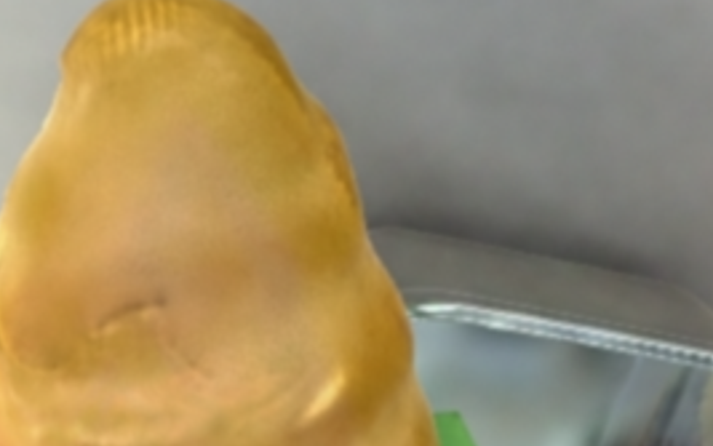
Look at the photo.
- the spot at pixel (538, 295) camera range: 23.9 centimeters.
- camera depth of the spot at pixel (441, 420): 15.4 centimeters.
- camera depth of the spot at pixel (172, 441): 11.8 centimeters.
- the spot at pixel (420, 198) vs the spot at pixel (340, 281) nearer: The spot at pixel (340, 281).
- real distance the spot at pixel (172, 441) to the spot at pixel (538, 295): 13.5 centimeters.
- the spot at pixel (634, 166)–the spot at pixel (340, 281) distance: 15.7 centimeters.
